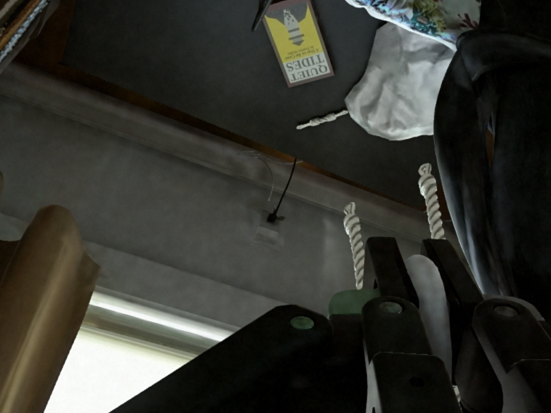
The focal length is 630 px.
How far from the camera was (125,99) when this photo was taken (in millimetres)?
1953

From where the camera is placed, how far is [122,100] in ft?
6.417

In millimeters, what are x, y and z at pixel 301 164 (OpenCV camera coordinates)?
(86, -140, 2088)

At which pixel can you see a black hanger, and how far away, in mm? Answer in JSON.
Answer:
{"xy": [258, 19], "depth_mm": 966}

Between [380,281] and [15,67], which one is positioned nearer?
[380,281]

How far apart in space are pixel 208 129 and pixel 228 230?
1.291ft

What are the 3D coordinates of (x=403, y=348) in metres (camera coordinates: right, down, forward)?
(0.023, 0.025, 0.111)

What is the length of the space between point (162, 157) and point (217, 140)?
0.208m

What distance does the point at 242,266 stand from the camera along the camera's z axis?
5.636 ft

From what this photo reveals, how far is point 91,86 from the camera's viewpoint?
75.83 inches

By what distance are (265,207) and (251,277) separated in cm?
28.5

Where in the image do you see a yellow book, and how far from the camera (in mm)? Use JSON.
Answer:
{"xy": [302, 35], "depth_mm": 1247}

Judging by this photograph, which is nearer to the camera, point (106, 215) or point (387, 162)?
point (387, 162)

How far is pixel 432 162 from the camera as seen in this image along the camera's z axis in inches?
58.00

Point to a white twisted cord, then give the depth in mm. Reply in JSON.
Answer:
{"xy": [427, 191], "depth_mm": 563}

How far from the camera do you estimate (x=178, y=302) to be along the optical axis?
1467 millimetres

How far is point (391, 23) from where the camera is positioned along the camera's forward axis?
1217mm

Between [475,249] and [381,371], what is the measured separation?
595 mm

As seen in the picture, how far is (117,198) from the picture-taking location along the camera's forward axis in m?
1.705

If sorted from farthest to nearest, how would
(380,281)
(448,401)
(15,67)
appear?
1. (15,67)
2. (380,281)
3. (448,401)
